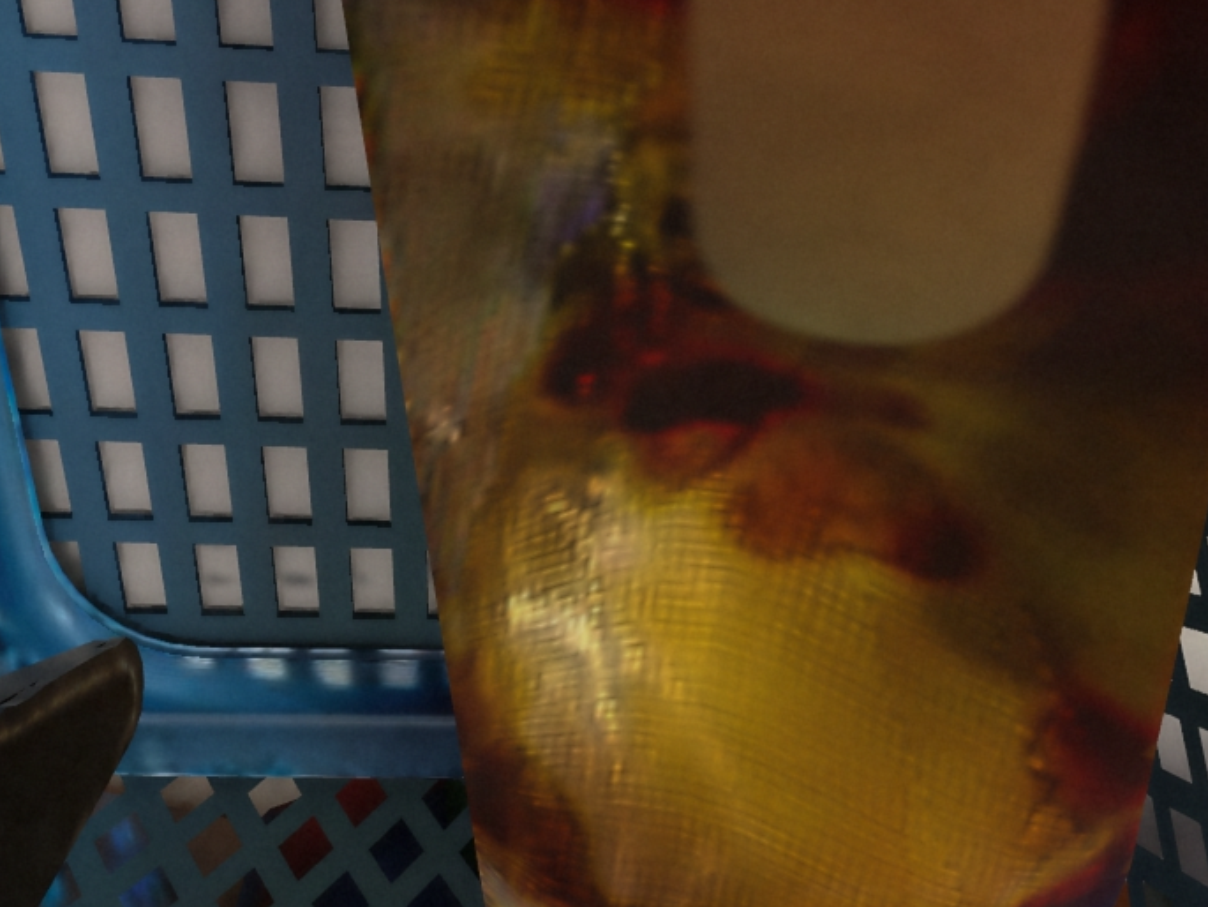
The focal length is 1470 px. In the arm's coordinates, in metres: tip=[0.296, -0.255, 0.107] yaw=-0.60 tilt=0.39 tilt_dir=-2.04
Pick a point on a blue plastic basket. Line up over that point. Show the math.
Blue plastic basket: at (321, 719)
Spot straight below the gripper: (746, 405)
Offset right in the image ≈ -0.086 m
Offset up in the image ≈ -0.170 m
Image right, in the arm's axes = (cos(yaw), sin(yaw)) = (cos(-0.60), sin(-0.60)) = (0.825, -0.565)
Image up, in the arm's axes = (-sin(yaw), cos(yaw)) = (0.565, 0.825)
Move = offset right × image right + offset up × image up = -0.086 × (0.825, -0.565) + (-0.170) × (0.565, 0.825) = (-0.167, -0.092) m
Goal = tip + move = (0.296, -0.255) + (-0.167, -0.092) = (0.129, -0.347) m
Length of the move = √((-0.167)² + (-0.092)²) = 0.191 m
Lined up to begin with (within 0.02 m)? 0.191 ≥ 0.02, so no
